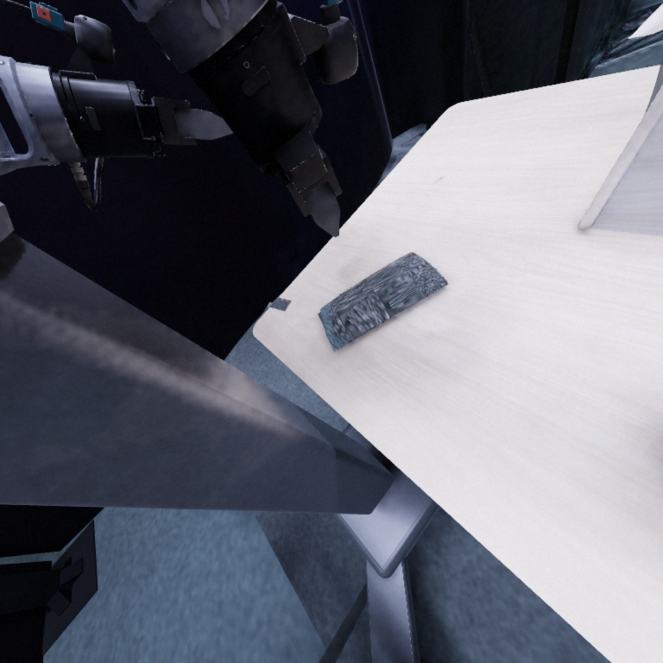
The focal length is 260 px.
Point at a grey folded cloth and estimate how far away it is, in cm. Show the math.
Pixel: (358, 312)
Edges: (324, 330), (432, 265)
Size in the image = sqrt((432 - 324)^2 + (330 - 265)^2) = 126 px
Real size: about 15.6 cm
Distance from the camera = focal length * real size / size in the image = 260 * 15.6 / 126 = 32.2 cm
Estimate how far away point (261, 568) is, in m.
0.808
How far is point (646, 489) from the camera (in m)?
0.168
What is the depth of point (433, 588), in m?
0.616
